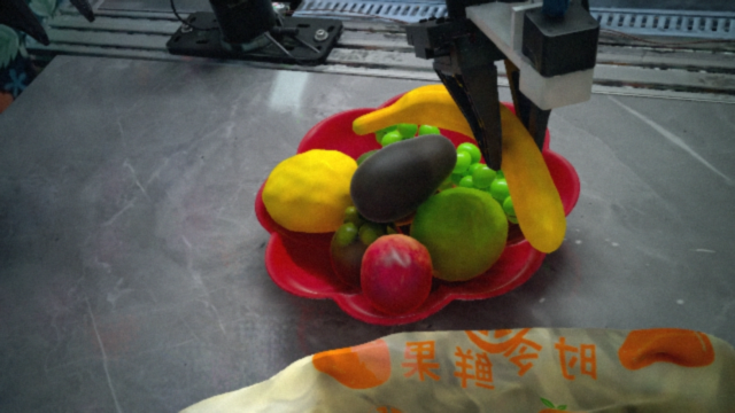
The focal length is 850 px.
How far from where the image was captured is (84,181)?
842 mm

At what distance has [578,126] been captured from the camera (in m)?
0.758

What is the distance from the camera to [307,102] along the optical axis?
0.862m

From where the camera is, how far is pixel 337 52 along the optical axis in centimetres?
91.1

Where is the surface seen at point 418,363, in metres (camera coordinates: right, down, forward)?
(0.031, 0.094, 0.509)

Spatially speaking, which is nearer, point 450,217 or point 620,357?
point 620,357

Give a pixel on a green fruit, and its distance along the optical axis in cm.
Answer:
(455, 239), 60.9 cm

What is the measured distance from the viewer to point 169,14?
1.037 m

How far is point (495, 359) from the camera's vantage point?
51.5cm

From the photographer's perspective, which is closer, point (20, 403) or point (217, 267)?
point (20, 403)

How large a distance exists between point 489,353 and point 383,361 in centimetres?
6.5

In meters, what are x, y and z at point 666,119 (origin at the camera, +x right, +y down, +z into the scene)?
(0.261, -0.076, 0.742)

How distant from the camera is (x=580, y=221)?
68.1 centimetres

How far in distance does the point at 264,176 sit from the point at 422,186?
215mm

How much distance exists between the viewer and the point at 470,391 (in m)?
0.509

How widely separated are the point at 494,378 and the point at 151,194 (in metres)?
0.428

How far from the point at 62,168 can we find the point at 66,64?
0.653ft

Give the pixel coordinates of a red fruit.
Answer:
[386, 279]

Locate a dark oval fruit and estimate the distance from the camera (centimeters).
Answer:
(431, 161), 63.5 centimeters

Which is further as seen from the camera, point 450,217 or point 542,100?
point 450,217

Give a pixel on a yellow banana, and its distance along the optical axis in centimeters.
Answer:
(538, 203), 49.8 centimeters
